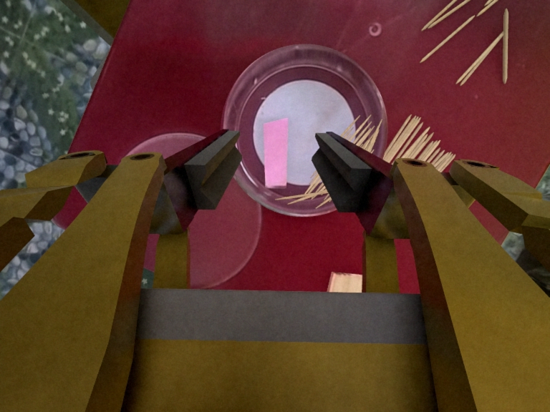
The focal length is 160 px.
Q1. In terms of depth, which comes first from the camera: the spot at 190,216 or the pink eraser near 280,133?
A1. The spot at 190,216.

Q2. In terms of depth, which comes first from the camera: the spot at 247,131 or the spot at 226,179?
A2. The spot at 226,179.

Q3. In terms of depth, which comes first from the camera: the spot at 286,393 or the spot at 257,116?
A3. The spot at 286,393.

